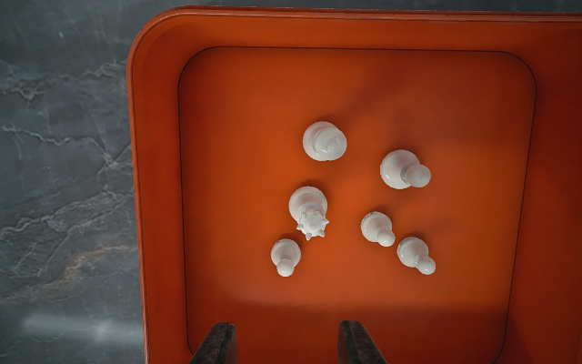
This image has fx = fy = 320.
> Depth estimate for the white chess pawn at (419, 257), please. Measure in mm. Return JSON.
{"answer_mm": 162}
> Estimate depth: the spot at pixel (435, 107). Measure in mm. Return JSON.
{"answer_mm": 167}
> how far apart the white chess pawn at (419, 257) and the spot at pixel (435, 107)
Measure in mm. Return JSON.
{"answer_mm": 76}
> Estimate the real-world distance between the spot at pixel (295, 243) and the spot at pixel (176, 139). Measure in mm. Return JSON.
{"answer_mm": 81}
